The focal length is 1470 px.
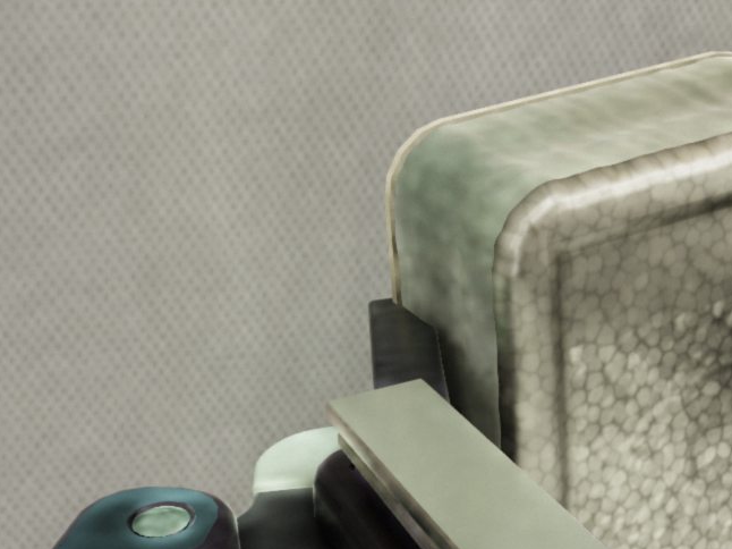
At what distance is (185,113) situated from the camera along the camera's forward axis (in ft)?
0.73

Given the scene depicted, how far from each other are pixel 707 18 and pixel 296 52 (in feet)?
0.23

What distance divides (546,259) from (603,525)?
3.2cm

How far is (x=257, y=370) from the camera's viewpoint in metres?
0.24

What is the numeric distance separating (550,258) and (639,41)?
0.371 feet

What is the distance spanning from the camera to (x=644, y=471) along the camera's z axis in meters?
0.15

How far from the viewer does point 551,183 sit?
0.14m

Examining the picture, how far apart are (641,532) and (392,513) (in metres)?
0.05

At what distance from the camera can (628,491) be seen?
154mm

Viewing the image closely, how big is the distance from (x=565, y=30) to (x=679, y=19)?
2.1 cm

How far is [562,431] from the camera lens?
0.484 ft

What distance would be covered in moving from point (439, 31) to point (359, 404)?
12.0cm

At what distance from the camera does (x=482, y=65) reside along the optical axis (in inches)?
9.25

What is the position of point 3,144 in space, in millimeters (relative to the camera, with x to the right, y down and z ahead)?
(-53, -19, 214)

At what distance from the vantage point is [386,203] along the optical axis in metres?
0.16

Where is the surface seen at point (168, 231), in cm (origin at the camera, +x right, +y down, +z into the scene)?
(-3.1, -0.7, 22.8)

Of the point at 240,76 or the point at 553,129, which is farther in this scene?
the point at 240,76

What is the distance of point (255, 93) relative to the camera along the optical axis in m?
0.22

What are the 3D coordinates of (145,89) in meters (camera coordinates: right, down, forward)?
(-0.033, -0.027, 0.218)
